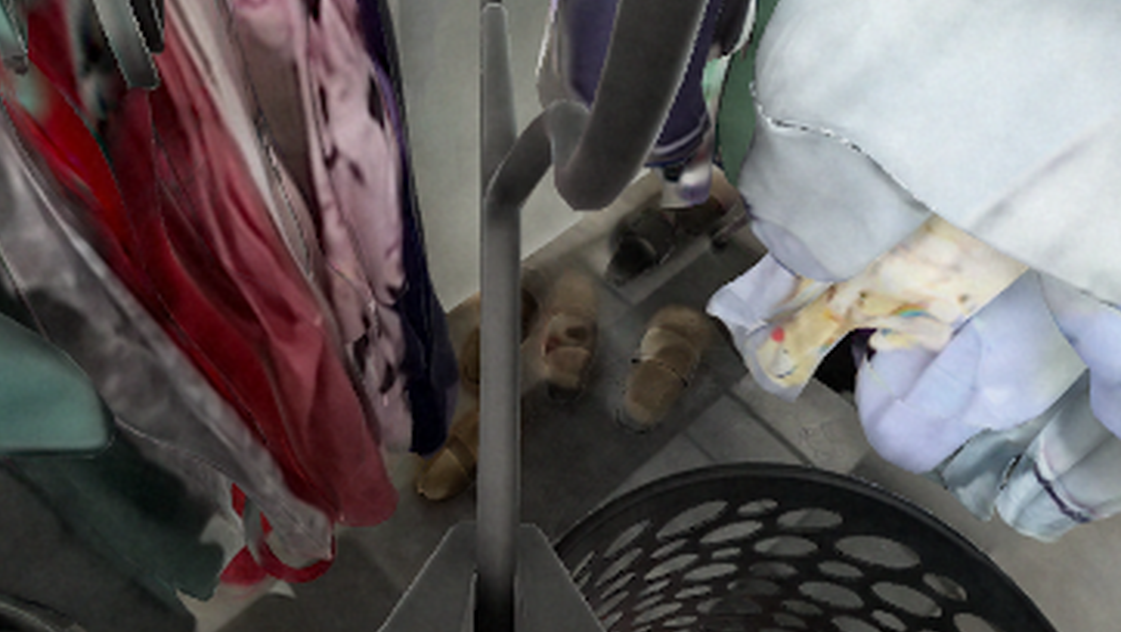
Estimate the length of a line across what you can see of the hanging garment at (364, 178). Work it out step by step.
True span ≈ 4.7 cm
Opposite edges: (335, 184), (411, 170)
Apparent span = √((411 − 335)² + (184 − 170)²) = 77 px
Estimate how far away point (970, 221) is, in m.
0.442
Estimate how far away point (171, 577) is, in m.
0.608
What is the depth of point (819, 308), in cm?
60.4
